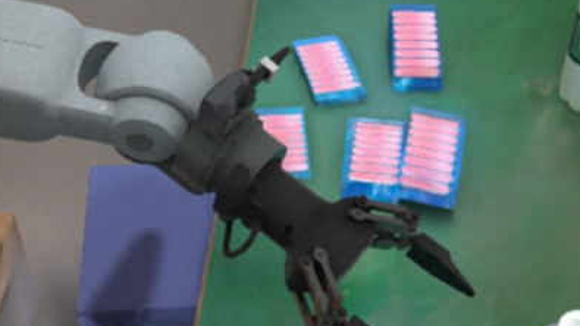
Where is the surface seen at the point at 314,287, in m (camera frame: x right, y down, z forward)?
(0.018, 0.088, 0.736)

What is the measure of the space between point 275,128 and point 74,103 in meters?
0.402

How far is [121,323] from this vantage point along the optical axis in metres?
1.377

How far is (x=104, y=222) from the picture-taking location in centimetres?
145.3

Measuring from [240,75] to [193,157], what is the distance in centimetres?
7.2

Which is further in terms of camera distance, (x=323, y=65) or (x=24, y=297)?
(x=24, y=297)

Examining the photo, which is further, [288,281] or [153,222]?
[153,222]

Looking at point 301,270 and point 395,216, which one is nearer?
point 301,270

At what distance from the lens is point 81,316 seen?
1.336 meters

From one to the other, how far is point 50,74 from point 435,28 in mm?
586

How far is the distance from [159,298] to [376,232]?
0.592 metres

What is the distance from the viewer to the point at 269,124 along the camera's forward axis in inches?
45.42

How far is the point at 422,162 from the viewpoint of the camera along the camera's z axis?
3.448ft

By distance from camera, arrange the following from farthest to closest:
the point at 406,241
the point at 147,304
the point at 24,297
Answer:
the point at 24,297, the point at 147,304, the point at 406,241

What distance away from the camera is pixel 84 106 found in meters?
0.774

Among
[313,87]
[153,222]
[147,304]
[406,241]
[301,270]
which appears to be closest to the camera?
[301,270]

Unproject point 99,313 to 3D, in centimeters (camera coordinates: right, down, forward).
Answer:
(-24.9, 19.6, 133.5)

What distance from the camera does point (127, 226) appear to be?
1.446 m

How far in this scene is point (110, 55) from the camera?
797 mm

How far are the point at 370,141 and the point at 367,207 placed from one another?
32.4 centimetres

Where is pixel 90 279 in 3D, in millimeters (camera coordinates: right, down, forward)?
(-268, 157, 1372)

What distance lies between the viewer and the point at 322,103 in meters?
1.182

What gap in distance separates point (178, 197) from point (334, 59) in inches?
15.00
